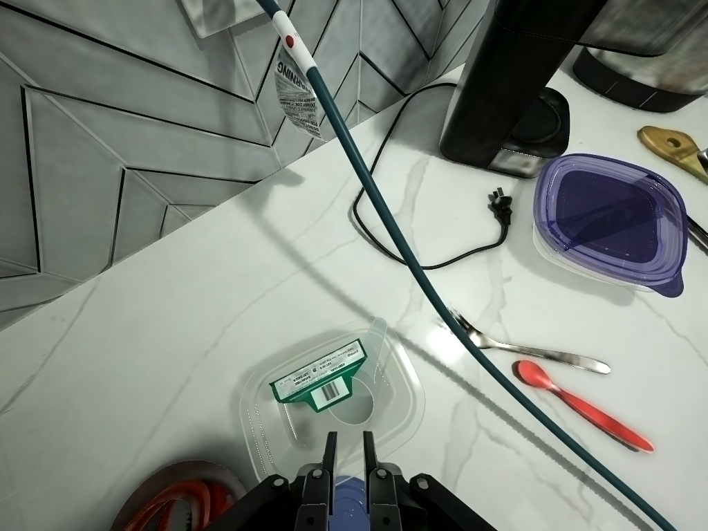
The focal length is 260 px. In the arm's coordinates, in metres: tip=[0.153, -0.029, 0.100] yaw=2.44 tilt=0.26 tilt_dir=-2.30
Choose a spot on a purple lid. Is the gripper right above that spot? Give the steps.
Purple lid: pixel (601, 194)
Where the gripper would land: (351, 418)
Error right in the image ≈ 0.317 m
Error up in the image ≈ 0.251 m
Image right, in the arm's axes = (cos(yaw), sin(yaw)) = (cos(2.44), sin(2.44)) = (-0.764, 0.645)
Image up, in the arm's axes = (-sin(yaw), cos(yaw)) = (-0.645, -0.764)
Move = error right × image right + error up × image up = 0.317 × (-0.764, 0.645) + 0.251 × (-0.645, -0.764) = (-0.404, 0.013) m
Target = tip + move = (0.153, -0.029) + (-0.404, 0.013) = (-0.251, -0.016) m
Distance to move = √((-0.404)² + 0.013²) = 0.404 m
Lined up (within 0.02 m)? 0.404 ≥ 0.02, so no
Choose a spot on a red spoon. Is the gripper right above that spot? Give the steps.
Red spoon: pixel (530, 371)
Where the gripper would land: (351, 418)
Error right in the image ≈ 0.205 m
Error up in the image ≈ 0.041 m
Image right, in the arm's axes = (cos(yaw), sin(yaw)) = (cos(2.44), sin(2.44)) = (-0.764, 0.645)
Image up, in the arm's axes = (-sin(yaw), cos(yaw)) = (-0.645, -0.764)
Move = error right × image right + error up × image up = 0.205 × (-0.764, 0.645) + 0.041 × (-0.645, -0.764) = (-0.183, 0.101) m
Target = tip + move = (0.153, -0.029) + (-0.183, 0.101) = (-0.030, 0.072) m
Distance to move = √((-0.183)² + 0.101²) = 0.209 m
Lined up (within 0.02 m)? 0.209 ≥ 0.02, so no
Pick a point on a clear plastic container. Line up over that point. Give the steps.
Clear plastic container: pixel (555, 256)
Where the gripper would land: (351, 418)
Error right in the image ≈ 0.243 m
Error up in the image ≈ 0.170 m
Image right, in the arm's axes = (cos(yaw), sin(yaw)) = (cos(2.44), sin(2.44)) = (-0.764, 0.645)
Image up, in the arm's axes = (-sin(yaw), cos(yaw)) = (-0.645, -0.764)
Move = error right × image right + error up × image up = 0.243 × (-0.764, 0.645) + 0.170 × (-0.645, -0.764) = (-0.295, 0.027) m
Target = tip + move = (0.153, -0.029) + (-0.295, 0.027) = (-0.142, -0.002) m
Distance to move = √((-0.295)² + 0.027²) = 0.296 m
Lined up before the move (within 0.02 m)? 0.296 ≥ 0.02, so no
